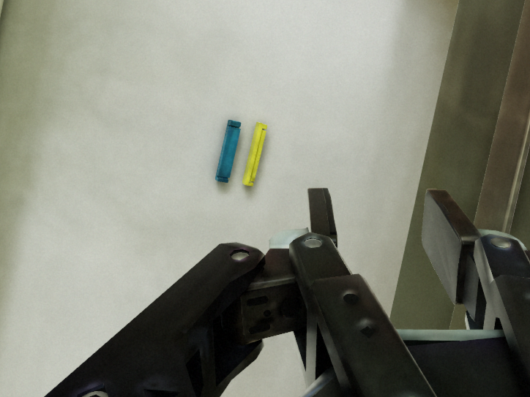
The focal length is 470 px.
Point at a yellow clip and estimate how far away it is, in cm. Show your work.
Location: (252, 161)
Endpoints: (247, 185), (262, 122)
Size in pixels = √((262 − 247)² + (185 − 122)²) = 65 px
Actual size ≈ 6.5 cm
Distance = focal length × actual size / size in pixels = 470 × 6.5 / 65 = 47.0 cm
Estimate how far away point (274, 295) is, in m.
0.114
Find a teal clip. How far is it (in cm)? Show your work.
Location: (225, 173)
Endpoints: (221, 182), (235, 120)
Size in pixels = √((235 − 221)² + (182 − 120)²) = 64 px
Actual size ≈ 6.2 cm
Distance = focal length × actual size / size in pixels = 470 × 6.2 / 64 = 45.5 cm
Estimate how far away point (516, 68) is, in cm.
23.5
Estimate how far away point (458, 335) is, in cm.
9.4
